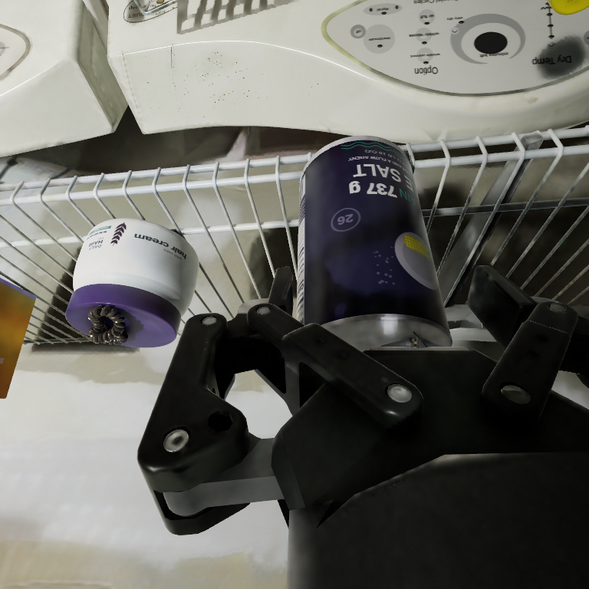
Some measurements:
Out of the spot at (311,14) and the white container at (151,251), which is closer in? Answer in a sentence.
Of the spot at (311,14) and the white container at (151,251), nearest the camera position is the white container at (151,251).

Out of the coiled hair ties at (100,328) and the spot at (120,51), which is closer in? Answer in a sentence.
Of the coiled hair ties at (100,328) and the spot at (120,51), nearest the camera position is the coiled hair ties at (100,328).

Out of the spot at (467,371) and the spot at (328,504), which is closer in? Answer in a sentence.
Of the spot at (467,371) and the spot at (328,504), nearest the camera position is the spot at (328,504).

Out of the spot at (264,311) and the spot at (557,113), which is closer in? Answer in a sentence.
Of the spot at (264,311) and the spot at (557,113), nearest the camera position is the spot at (264,311).

